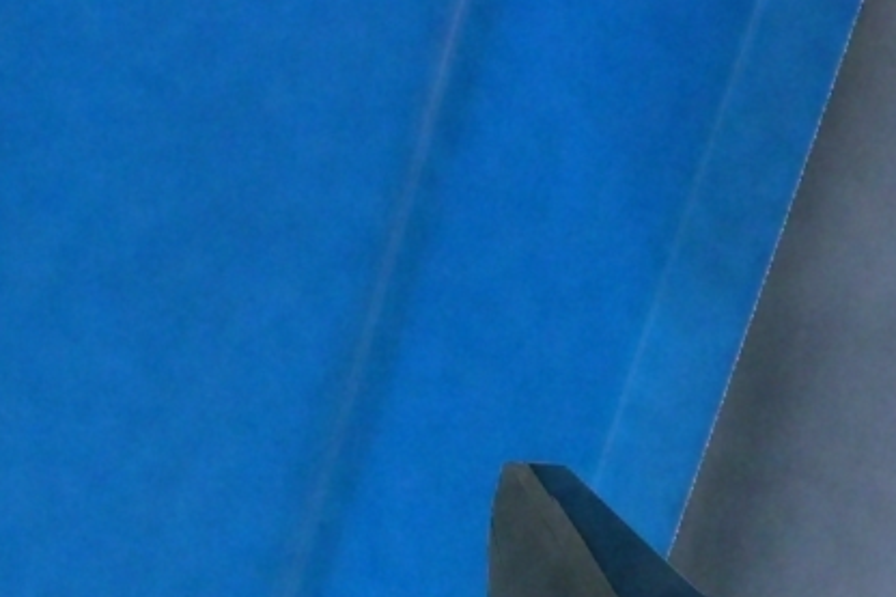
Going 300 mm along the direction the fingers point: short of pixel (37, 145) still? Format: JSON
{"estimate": false}
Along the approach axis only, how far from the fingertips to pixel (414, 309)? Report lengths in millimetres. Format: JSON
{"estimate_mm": 133}
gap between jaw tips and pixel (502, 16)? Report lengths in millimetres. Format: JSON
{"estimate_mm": 209}
